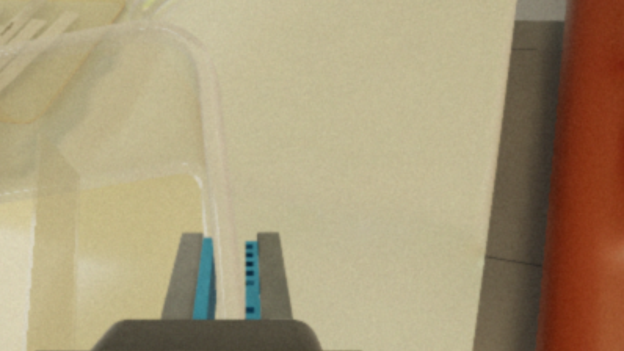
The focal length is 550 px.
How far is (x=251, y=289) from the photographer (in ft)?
0.412

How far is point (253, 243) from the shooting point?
14.4 centimetres

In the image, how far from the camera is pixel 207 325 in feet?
0.188

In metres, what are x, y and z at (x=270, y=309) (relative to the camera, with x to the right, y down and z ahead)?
(-0.009, 0.029, 0.117)

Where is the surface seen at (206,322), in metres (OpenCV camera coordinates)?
(-0.011, 0.016, 0.058)

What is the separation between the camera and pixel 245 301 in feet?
0.397

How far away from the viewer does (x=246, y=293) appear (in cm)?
12.4

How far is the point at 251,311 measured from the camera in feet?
0.394

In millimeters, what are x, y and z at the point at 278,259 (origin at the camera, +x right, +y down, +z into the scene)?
(-8, 21, 135)

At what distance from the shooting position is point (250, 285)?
0.127 m

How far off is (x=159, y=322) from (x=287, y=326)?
14mm

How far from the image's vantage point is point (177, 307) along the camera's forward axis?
115 millimetres

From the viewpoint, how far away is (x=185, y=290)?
0.396ft
